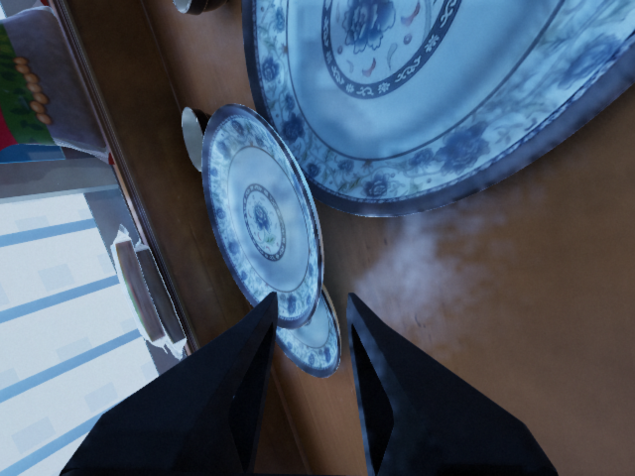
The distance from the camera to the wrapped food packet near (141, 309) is 26.0 cm.
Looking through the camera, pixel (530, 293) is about 9.6 cm away.
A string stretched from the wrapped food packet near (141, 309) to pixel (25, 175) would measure 24.0 cm.
